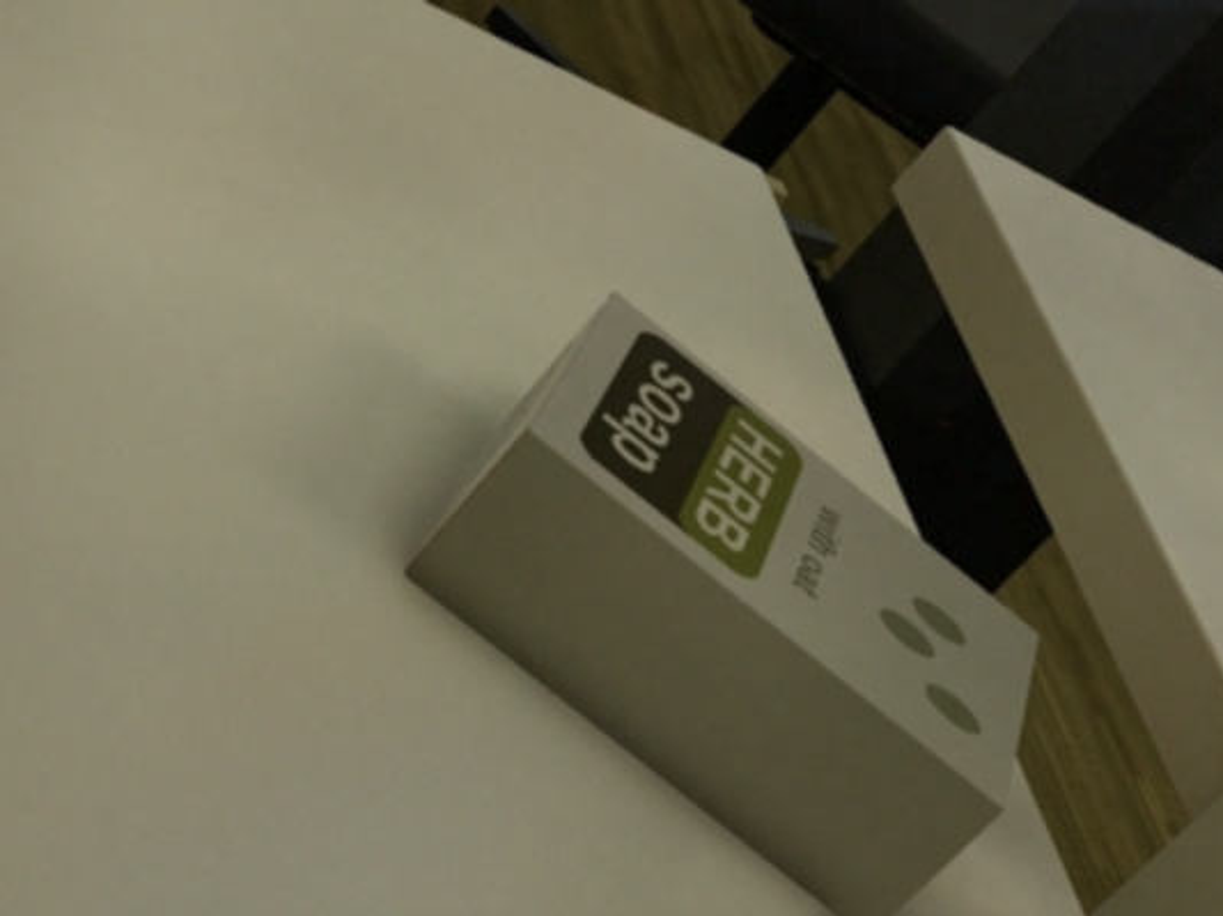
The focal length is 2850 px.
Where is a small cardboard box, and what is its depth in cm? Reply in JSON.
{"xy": [767, 685], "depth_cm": 53.9}
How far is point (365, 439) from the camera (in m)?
0.571
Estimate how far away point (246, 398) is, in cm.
55.4
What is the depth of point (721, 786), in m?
0.550
